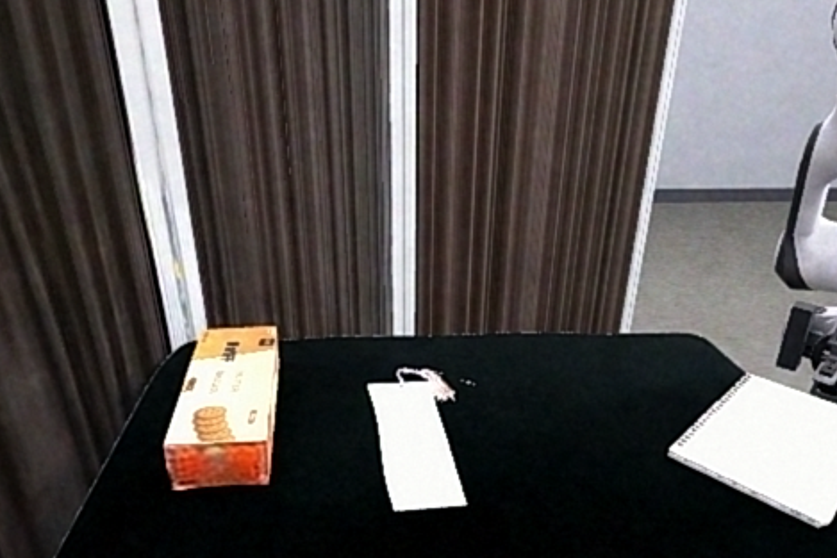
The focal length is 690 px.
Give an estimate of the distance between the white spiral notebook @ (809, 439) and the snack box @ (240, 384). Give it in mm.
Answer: 583
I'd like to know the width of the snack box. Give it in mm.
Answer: 92
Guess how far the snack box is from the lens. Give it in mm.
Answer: 695
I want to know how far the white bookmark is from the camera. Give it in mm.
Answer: 753
